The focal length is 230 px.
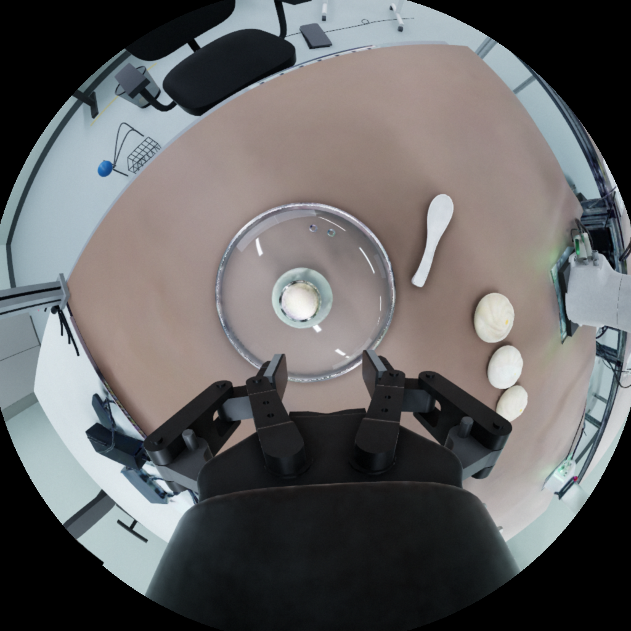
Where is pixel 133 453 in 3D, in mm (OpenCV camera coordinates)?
(-395, 300, 312)

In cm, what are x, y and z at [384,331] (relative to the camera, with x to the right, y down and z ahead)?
(9.2, 2.2, 29.2)

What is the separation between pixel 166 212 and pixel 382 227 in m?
0.325

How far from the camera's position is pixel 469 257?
284mm

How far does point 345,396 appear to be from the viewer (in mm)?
326

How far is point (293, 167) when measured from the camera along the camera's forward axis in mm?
265

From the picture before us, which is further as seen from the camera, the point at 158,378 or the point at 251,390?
the point at 158,378

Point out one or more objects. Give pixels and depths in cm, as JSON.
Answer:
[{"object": "white bun", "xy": [516, 400], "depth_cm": 29.4}, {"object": "white spoon", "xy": [442, 214], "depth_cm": 26.7}, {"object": "clear glass lid", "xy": [282, 299], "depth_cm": 22.8}]

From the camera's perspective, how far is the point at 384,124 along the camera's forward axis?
0.247 m

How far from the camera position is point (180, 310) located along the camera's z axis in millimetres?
303

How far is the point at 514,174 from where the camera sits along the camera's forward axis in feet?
0.818

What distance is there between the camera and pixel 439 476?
4.5 cm

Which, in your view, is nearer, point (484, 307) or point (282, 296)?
point (282, 296)

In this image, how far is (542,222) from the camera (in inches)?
10.39

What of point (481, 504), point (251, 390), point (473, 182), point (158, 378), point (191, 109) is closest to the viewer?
point (481, 504)

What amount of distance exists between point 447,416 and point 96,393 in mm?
653

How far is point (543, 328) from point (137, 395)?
852 millimetres

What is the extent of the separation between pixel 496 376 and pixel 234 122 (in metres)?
0.594
